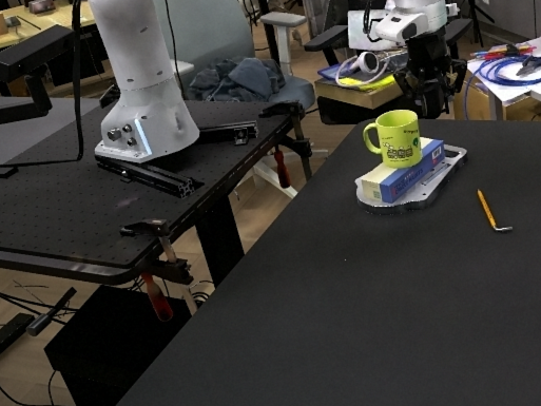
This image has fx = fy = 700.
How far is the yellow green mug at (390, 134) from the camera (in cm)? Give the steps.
Actual size ≈ 12.3 cm
Endpoints: (388, 111), (395, 168)
Size in pixels = √((395 − 388)² + (168 − 111)²) = 57 px
Distance from the camera = focal length × actual size / size in pixels = 700 × 12.3 / 57 = 151.1 cm
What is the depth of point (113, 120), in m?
1.42
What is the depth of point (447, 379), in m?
1.01
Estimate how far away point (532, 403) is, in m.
0.94
